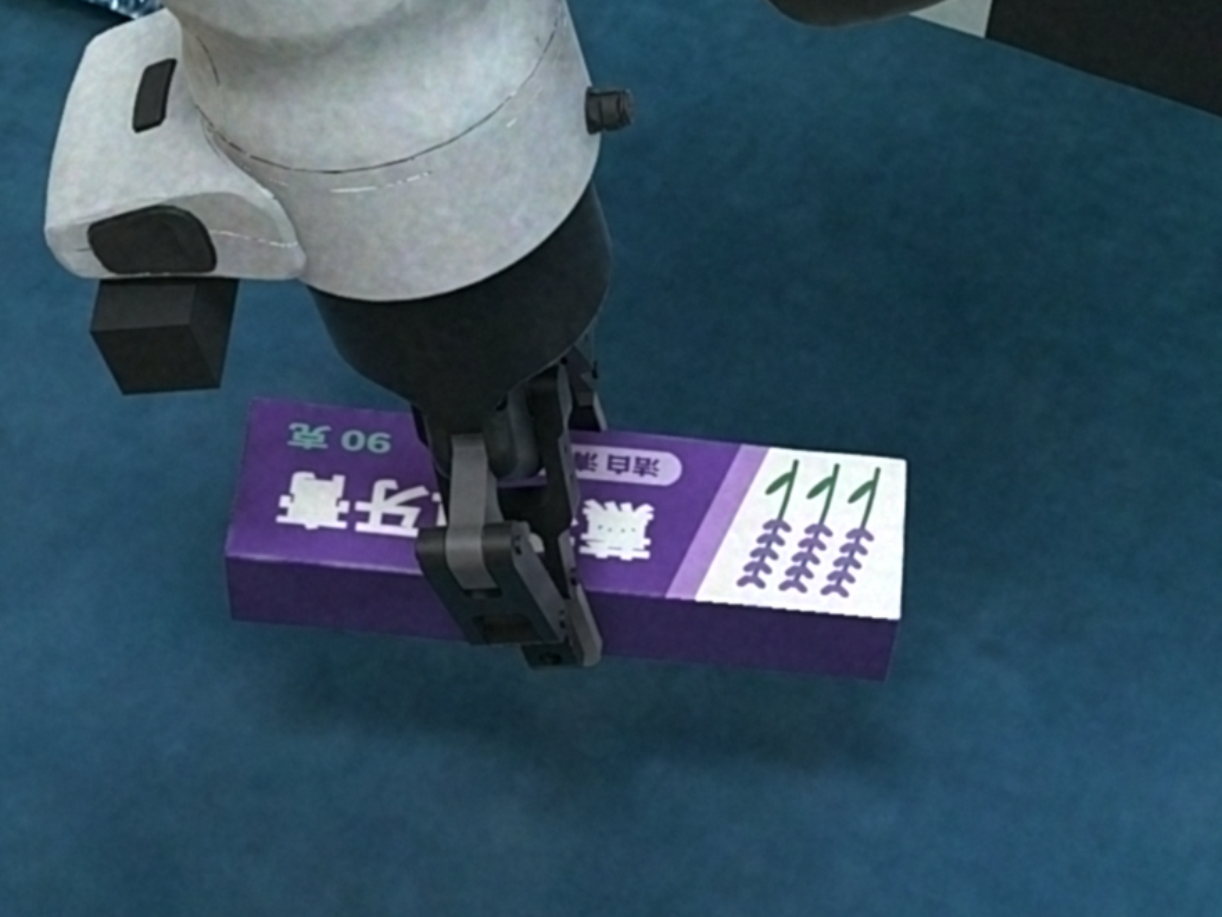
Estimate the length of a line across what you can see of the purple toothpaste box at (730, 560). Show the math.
Actual size ≈ 6.2 cm
Edge pixels: (721, 665), (742, 444)
Apparent size = sqrt((742 - 721)^2 + (665 - 444)^2) = 222 px
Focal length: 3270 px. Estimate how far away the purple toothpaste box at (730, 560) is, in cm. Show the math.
Depth = focal length * actual size / apparent size = 3270 * 6.2 / 222 = 91.3 cm
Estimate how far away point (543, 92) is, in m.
0.735
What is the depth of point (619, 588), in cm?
88.4
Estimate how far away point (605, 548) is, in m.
0.891
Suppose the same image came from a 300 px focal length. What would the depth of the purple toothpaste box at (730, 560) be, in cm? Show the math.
Depth = focal length * actual size / apparent size = 300 * 6.2 / 222 = 8.4 cm
